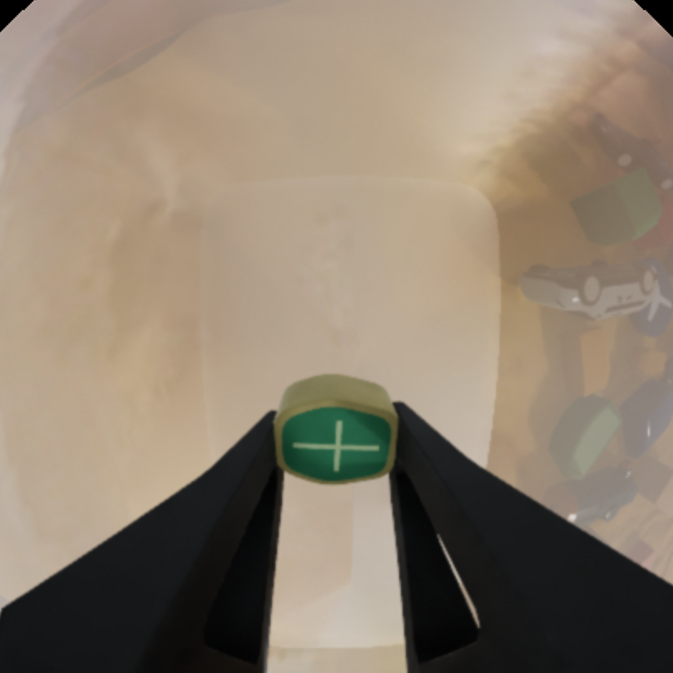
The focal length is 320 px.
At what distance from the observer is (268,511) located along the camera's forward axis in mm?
67

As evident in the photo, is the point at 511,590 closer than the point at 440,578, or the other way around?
the point at 511,590

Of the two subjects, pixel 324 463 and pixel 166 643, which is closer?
pixel 166 643

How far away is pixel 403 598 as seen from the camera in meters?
0.056

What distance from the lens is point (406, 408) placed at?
7.4 centimetres

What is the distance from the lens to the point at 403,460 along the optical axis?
0.064 m

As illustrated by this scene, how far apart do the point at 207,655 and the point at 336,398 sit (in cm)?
5.5

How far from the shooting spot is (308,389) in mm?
76

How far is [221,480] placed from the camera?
46 mm

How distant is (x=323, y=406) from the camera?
70 millimetres

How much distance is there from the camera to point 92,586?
20 millimetres

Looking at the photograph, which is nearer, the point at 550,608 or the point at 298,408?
the point at 550,608

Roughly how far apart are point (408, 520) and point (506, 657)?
4.7cm

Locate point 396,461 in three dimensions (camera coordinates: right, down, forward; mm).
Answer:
(14, 29, 71)

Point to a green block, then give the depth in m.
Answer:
(343, 408), 0.070 m

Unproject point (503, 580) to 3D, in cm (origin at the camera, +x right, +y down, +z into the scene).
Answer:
(1.7, 2.4, 2.2)

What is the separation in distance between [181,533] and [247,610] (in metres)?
0.039
